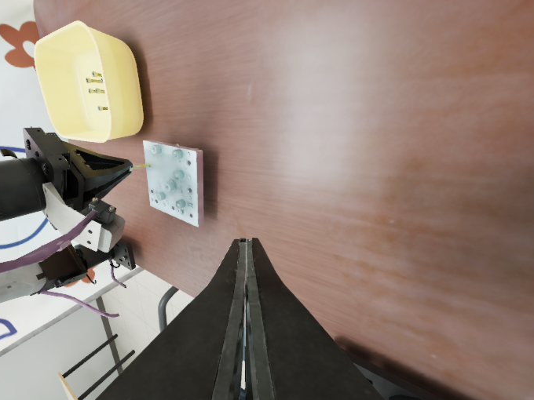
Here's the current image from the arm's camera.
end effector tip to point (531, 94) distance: 21 cm
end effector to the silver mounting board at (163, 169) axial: 22 cm
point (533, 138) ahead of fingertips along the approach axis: 8 cm
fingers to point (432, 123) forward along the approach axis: 11 cm
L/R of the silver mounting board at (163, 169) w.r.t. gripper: left
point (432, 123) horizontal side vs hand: right
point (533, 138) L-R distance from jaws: right 19 cm
